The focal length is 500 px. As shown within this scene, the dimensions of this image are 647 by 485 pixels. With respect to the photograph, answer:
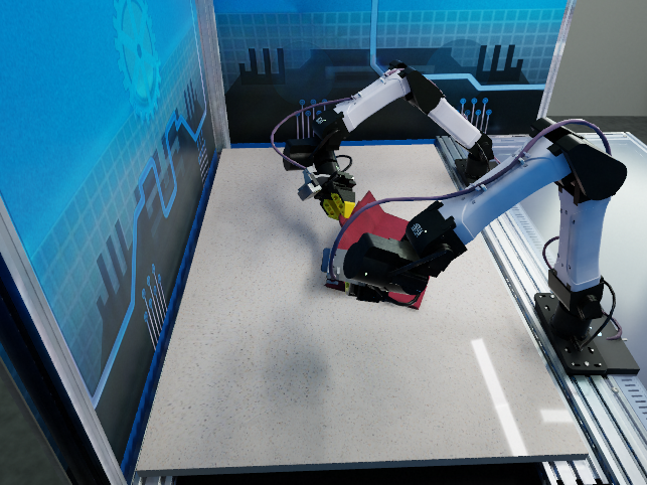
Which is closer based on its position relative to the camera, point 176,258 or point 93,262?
point 93,262

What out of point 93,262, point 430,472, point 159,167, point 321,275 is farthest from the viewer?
point 321,275

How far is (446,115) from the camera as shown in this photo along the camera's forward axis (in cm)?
127.2

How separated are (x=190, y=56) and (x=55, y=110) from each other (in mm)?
816

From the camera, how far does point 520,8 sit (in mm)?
1499

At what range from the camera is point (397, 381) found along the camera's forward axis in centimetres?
90.7

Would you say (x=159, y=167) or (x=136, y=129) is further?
(x=159, y=167)

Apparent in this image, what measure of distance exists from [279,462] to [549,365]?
54.2cm

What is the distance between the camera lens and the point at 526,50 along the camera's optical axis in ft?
5.17

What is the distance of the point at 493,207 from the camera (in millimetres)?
722

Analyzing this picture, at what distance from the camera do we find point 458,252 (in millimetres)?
744

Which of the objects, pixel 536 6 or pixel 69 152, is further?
pixel 536 6

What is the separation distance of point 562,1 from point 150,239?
1.38 meters

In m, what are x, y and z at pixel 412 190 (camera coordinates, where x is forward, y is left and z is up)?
(1.440, -0.254, 0.149)

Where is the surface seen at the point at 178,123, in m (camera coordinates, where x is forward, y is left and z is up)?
(1.204, 0.351, 0.289)

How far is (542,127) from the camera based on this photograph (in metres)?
0.71

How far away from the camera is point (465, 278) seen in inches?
44.60

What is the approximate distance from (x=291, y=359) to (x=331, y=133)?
518 mm

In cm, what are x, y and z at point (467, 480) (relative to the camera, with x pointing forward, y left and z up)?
(84.0, -23.8, -39.3)

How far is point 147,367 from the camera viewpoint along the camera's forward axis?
93.7 centimetres

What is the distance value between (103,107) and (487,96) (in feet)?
4.25

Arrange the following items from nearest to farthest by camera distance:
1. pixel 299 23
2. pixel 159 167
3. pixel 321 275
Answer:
pixel 159 167 < pixel 321 275 < pixel 299 23

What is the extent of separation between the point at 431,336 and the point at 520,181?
0.40m
